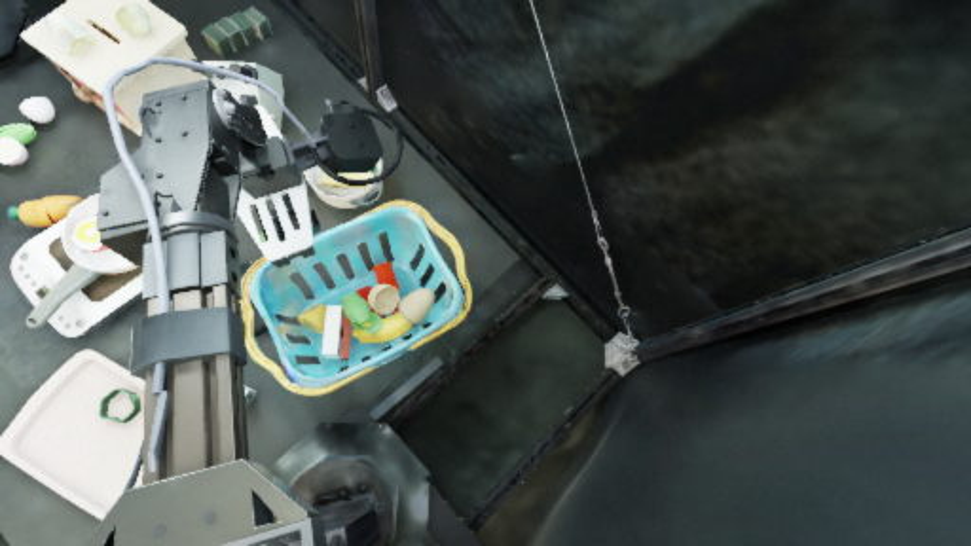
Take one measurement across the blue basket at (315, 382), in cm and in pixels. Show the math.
Real span ≈ 18.4 cm
Edges: (324, 231), (382, 363)
Span in the image = √((382 − 324)² + (363 − 231)²) = 144 px
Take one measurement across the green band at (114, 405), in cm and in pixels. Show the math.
Real span ≈ 5.1 cm
Edges: (100, 405), (139, 405)
Span in the image = 139 − 100 = 39 px
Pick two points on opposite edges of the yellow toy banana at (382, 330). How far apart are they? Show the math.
Real span ≈ 7.5 cm
Edges: (358, 340), (409, 320)
Span in the image = √((409 − 358)² + (340 − 320)²) = 55 px
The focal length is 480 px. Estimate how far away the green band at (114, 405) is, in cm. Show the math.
Depth = focal length × real span / span in the image = 480 × 5.1 / 39 = 62.8 cm
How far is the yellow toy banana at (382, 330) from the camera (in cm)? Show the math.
Depth = focal length × real span / span in the image = 480 × 7.5 / 55 = 65.5 cm
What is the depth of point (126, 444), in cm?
62.3
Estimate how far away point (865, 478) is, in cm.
21.2
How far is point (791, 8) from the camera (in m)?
0.29
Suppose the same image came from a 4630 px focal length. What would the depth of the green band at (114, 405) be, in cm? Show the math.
Depth = focal length × real span / span in the image = 4630 × 5.1 / 39 = 605.5 cm
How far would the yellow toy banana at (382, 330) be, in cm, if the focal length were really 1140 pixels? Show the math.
Depth = focal length × real span / span in the image = 1140 × 7.5 / 55 = 155.5 cm
